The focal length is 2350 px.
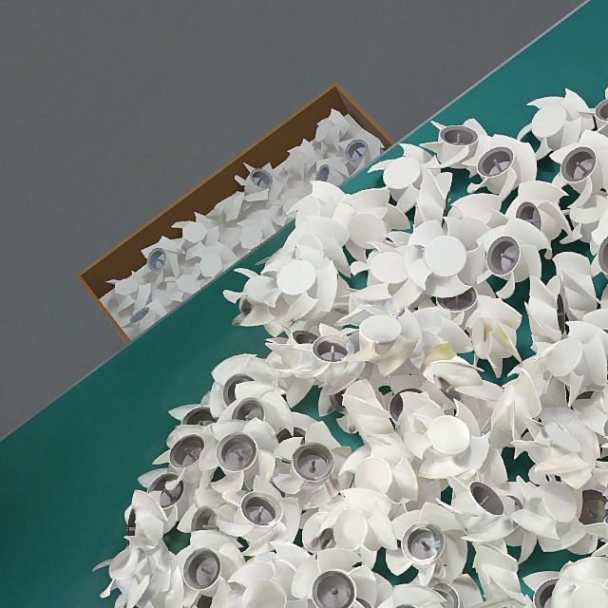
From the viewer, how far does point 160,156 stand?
2498 mm

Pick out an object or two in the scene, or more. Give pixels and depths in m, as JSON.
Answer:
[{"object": "rotor", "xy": [386, 331], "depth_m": 1.293}]

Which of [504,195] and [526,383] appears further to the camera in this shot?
[504,195]

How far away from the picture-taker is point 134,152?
8.244 feet

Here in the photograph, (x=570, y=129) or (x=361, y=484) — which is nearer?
(x=361, y=484)

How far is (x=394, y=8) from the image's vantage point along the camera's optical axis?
2507mm

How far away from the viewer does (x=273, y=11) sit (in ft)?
8.396

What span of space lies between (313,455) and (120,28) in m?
1.386

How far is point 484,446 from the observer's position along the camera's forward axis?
49.54 inches

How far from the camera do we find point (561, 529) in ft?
4.020

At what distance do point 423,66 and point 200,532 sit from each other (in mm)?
1234

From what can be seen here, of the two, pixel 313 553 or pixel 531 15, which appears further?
pixel 531 15

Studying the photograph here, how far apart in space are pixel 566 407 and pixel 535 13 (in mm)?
1205

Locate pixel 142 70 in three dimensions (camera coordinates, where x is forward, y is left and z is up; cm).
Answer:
(257.3, 17.8, 25.6)

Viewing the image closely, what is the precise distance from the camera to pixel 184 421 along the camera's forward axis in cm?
135.9

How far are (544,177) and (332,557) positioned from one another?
0.287 meters

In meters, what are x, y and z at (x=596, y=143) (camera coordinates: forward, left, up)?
(1.356, -0.169, 0.093)

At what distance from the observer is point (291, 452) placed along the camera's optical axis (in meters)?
1.302
